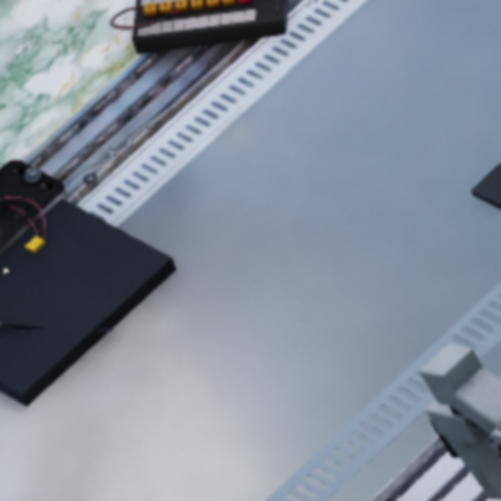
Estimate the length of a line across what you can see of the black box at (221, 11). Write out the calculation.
Real span ≈ 15.6 cm
Edge pixels: (112, 26), (289, 2)
Span in pixels = √((289 - 112)² + (26 - 2)²) = 179 px
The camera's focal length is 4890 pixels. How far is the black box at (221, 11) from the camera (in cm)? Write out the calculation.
Depth = focal length × real span / span in pixels = 4890 × 15.6 / 179 = 426.2 cm
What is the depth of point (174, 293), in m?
4.051
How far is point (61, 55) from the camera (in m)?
4.304
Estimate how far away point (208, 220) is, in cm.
410.0
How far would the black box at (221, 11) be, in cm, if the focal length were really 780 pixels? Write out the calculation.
Depth = focal length × real span / span in pixels = 780 × 15.6 / 179 = 68.0 cm
